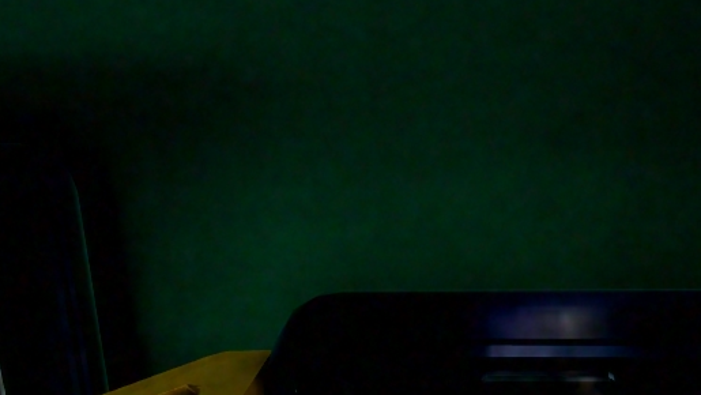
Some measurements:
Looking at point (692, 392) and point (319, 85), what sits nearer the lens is point (692, 392).
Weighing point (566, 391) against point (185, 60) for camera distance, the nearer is point (566, 391).
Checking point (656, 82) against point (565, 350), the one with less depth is point (565, 350).
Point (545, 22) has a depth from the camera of 4.3 inches.
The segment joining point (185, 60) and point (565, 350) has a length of 2.1 inches.
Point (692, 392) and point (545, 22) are 1.7 inches apart.
